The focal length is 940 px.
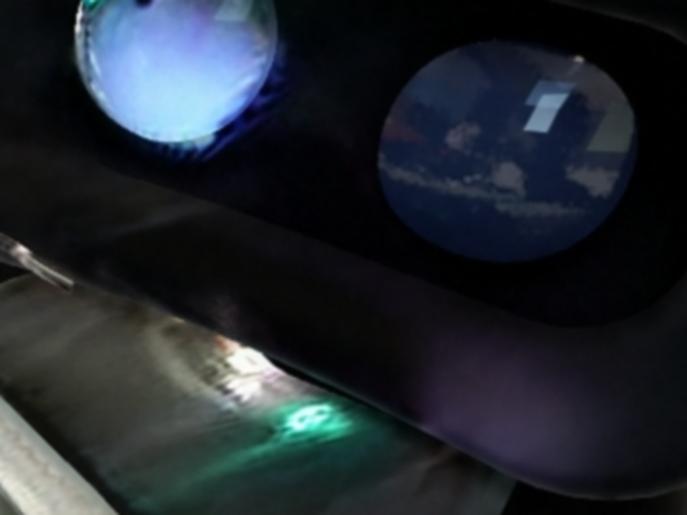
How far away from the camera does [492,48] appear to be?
0.15 m

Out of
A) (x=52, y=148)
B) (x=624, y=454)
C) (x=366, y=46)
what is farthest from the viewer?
(x=52, y=148)

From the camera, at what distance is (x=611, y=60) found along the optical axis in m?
0.15

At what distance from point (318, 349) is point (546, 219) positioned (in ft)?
0.14

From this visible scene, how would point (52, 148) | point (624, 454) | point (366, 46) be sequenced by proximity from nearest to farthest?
point (624, 454) < point (366, 46) < point (52, 148)

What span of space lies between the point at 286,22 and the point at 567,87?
0.167 feet

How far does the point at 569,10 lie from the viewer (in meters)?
0.15

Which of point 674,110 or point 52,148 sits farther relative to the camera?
point 52,148

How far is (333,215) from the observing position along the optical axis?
0.17 metres

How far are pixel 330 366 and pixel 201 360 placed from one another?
1.06 inches

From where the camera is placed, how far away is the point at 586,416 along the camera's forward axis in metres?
0.14

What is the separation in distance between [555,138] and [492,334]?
36 mm

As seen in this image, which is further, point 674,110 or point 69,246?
point 69,246

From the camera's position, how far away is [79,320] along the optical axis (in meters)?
0.18

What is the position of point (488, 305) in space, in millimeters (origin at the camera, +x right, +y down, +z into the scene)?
(26, 8, 170)

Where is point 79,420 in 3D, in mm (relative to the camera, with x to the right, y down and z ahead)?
(-44, 27, 158)

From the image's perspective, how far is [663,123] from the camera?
0.490 ft

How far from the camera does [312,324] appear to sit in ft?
0.53

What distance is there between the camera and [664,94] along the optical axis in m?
0.15

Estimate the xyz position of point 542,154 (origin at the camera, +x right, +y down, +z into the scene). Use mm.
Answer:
(31, -16, 148)

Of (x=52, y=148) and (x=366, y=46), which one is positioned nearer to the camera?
(x=366, y=46)

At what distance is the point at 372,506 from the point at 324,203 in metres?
0.05

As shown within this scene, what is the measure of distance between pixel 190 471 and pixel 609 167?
8.2 cm
